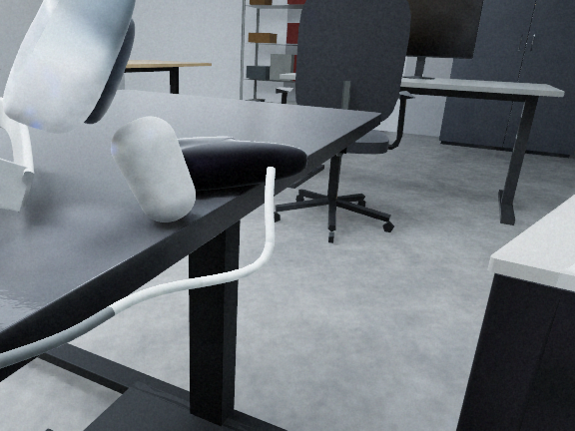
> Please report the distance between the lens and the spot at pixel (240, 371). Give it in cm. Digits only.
128.6
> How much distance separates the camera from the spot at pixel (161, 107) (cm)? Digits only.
73.1
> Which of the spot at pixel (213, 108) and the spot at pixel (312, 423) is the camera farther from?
spot at pixel (312, 423)
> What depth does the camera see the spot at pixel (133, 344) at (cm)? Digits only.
135.8
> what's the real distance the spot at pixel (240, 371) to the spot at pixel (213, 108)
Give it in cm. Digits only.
82.1
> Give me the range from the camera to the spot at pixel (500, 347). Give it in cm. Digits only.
32.1
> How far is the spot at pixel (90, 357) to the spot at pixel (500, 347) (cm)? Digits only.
108.0
